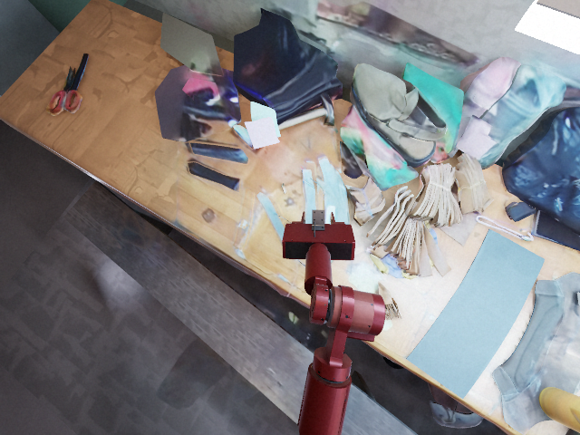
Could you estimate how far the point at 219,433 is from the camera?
about 1.27 m
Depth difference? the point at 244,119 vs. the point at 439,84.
about 0.17 m
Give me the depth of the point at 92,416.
about 1.33 m
